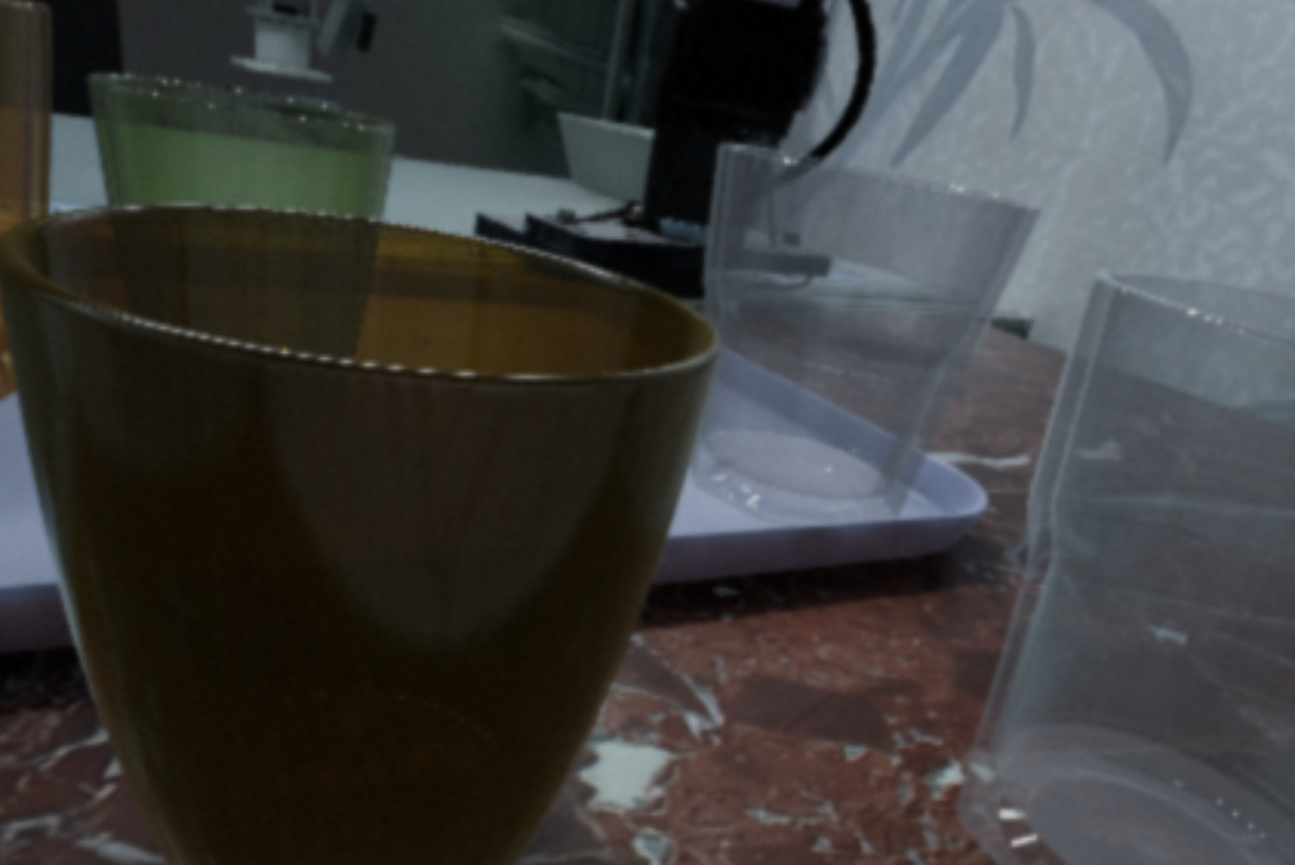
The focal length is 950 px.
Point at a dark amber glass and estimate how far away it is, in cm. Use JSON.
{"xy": [259, 457], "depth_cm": 7.5}
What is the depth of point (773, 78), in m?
0.511
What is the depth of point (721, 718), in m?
0.180
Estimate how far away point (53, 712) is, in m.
0.150
